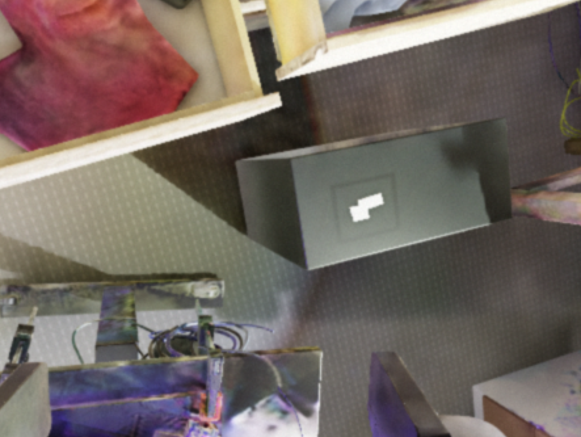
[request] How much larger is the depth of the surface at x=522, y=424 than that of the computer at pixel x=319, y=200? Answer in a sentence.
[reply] Depth difference is 24.0 inches.
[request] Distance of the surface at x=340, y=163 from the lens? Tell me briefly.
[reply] Close to 37.0 inches.
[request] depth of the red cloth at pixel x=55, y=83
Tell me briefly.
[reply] Looks like 23.5 inches.
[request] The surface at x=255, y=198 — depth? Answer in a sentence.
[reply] Its depth is about 46.9 inches.
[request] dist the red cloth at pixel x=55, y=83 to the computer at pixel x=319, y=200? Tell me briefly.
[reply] 21.1 inches
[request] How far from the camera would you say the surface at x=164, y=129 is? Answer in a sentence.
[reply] The camera is 21.2 inches from the surface at x=164, y=129.
